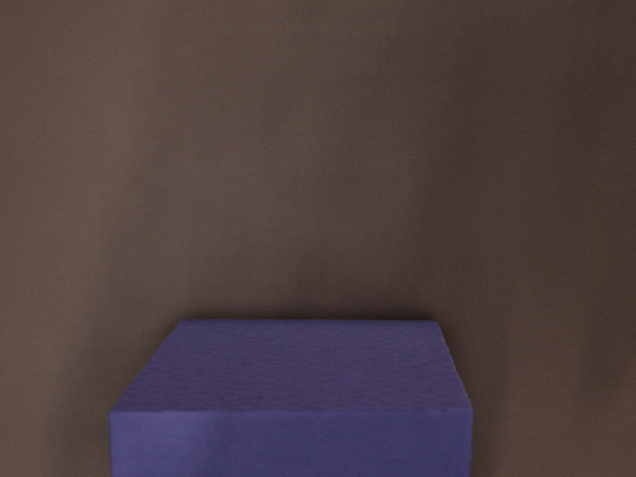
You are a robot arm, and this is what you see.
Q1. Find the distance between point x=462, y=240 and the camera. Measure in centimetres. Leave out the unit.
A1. 19.2

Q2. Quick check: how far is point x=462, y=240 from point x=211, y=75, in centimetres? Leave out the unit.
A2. 6.8

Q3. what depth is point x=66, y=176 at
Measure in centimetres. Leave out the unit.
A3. 19.4

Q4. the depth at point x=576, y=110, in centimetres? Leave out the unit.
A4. 18.6

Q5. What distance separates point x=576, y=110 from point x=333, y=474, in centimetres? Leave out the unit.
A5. 10.0

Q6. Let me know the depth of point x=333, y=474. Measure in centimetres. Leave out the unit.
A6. 13.8

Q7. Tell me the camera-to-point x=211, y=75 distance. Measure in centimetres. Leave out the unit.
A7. 18.9

